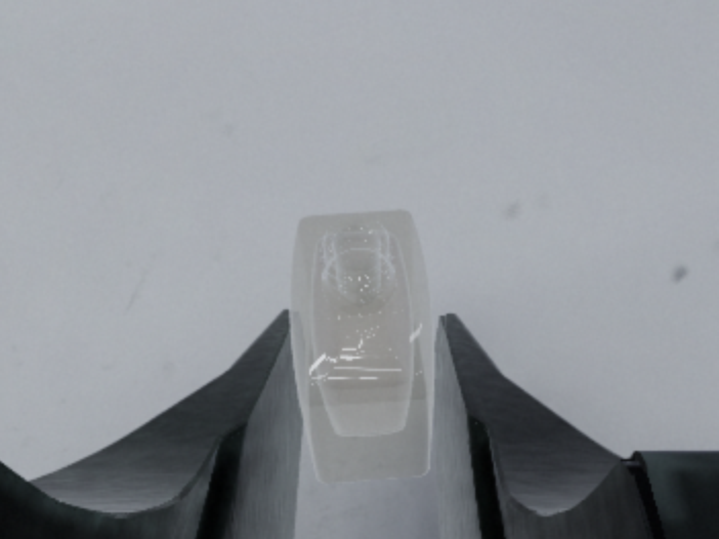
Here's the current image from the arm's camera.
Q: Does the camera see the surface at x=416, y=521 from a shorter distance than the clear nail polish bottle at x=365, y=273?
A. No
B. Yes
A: A. No
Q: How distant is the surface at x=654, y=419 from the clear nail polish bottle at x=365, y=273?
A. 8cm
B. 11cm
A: B. 11cm
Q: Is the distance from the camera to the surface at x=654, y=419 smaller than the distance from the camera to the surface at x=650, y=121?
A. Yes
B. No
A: A. Yes
